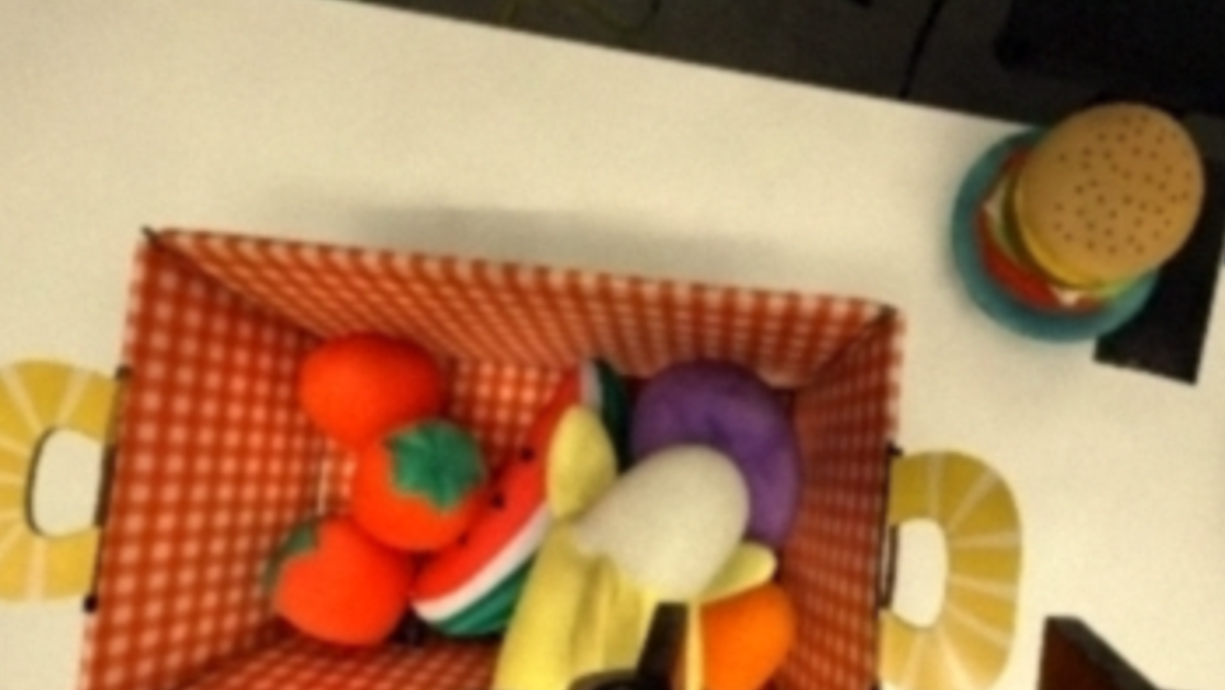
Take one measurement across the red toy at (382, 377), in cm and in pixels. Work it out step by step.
Physical size ≈ 5.3 cm
Edge pixels: (308, 414), (429, 354)
Size in pixels = sqrt((429 - 308)^2 + (414 - 354)^2) = 135 px
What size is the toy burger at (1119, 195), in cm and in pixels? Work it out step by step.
Physical size ≈ 6.7 cm
Edge pixels: (1053, 129), (1175, 251)
Size in pixels = sqrt((1175 - 1053)^2 + (251 - 129)^2) = 173 px
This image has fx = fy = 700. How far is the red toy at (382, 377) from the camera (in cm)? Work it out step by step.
Distance = focal length * physical size / size in pixels = 700 * 5.3 / 135 = 27.5 cm
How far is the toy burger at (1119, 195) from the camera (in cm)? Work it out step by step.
Distance = focal length * physical size / size in pixels = 700 * 6.7 / 173 = 27.1 cm
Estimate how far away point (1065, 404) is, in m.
0.331
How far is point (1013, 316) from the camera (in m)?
0.323
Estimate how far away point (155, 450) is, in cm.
24.8
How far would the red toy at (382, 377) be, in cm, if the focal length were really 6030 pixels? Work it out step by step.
Distance = focal length * physical size / size in pixels = 6030 * 5.3 / 135 = 236.7 cm
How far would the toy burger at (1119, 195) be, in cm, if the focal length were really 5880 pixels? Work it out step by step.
Distance = focal length * physical size / size in pixels = 5880 * 6.7 / 173 = 227.7 cm
